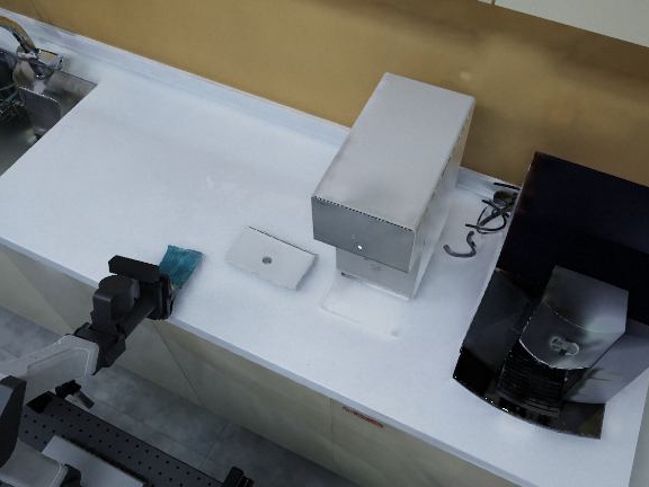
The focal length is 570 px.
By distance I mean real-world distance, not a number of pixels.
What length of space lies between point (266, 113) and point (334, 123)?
20.0 centimetres

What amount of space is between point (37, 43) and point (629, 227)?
1686 millimetres

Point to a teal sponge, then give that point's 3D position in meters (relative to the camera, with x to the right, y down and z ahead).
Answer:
(178, 273), at (-0.317, 0.065, 1.266)

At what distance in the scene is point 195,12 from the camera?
1406 mm

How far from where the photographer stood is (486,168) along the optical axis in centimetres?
135.2

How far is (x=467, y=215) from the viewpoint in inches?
53.61

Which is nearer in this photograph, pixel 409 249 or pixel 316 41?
pixel 409 249

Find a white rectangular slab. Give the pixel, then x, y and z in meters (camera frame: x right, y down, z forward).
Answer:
(274, 266), at (-0.109, 0.051, 1.265)

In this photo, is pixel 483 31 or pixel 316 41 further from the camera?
pixel 316 41

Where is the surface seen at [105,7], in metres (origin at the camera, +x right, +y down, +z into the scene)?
(-0.578, -0.625, 1.548)

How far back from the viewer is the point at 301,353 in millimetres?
1178

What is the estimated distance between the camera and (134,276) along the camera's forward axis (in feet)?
3.568

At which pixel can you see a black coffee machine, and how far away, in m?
(561, 291), 0.855 m

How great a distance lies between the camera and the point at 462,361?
1.113 meters

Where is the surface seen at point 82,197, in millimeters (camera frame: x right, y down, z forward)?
(-584, -111, 1418)

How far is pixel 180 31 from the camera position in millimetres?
1481

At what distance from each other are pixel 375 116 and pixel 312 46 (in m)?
0.397

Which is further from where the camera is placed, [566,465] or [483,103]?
[483,103]

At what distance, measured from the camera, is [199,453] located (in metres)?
1.906

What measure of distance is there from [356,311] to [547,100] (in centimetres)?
58.1
